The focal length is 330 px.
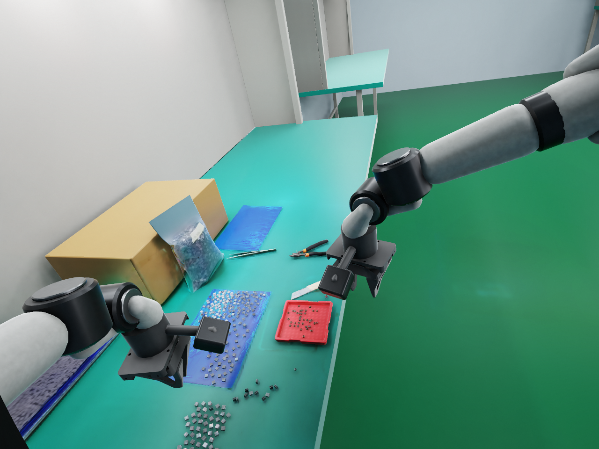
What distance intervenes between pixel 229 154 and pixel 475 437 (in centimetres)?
148.4

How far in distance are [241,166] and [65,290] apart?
3.810ft

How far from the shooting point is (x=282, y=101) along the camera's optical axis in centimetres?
180.4

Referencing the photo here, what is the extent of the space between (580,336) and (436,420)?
70.2cm

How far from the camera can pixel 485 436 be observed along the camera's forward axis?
1082mm

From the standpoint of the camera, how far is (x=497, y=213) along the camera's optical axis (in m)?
2.077

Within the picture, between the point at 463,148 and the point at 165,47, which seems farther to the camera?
the point at 165,47

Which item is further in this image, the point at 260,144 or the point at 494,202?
the point at 494,202

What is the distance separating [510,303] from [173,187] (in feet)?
4.949

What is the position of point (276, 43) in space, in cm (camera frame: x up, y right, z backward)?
(91.1, -11.6, -164.7)

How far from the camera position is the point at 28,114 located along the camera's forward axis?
2.478 feet

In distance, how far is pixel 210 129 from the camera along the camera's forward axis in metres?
1.483

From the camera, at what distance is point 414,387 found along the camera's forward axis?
125.2 centimetres

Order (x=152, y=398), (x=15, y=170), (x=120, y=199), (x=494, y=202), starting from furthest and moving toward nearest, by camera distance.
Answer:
(x=494, y=202) > (x=120, y=199) > (x=15, y=170) > (x=152, y=398)

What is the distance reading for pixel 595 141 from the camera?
0.355m

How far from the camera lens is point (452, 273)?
1.712m

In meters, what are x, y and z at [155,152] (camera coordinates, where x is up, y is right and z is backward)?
(0.253, -0.505, -1.145)
